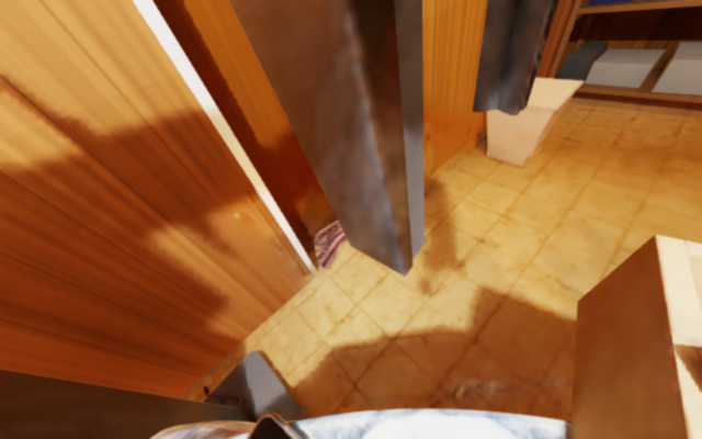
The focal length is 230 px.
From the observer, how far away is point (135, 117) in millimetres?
486

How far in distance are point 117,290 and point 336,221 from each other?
87.0 centimetres

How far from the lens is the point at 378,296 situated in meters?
1.01

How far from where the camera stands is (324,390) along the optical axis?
0.82 m

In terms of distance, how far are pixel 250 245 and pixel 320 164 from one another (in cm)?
84.3

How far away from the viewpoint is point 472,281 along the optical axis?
97.2cm

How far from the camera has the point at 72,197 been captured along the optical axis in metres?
0.48

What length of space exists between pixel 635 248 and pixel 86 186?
173.5cm

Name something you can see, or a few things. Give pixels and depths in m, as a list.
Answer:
- striped rug (324, 260): 1.186 m

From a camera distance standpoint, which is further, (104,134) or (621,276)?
(104,134)

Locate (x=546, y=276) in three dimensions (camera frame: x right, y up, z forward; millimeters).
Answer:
(773, -223, 926)

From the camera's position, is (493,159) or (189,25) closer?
(189,25)

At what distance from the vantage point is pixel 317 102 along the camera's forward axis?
1.39 inches

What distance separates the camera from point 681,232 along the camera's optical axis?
3.052ft

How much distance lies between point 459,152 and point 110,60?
1533 millimetres

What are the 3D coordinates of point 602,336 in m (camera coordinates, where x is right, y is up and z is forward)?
(0.147, -0.068, 0.137)

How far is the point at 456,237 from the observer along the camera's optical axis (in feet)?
3.70

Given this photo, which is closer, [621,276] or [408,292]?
[621,276]
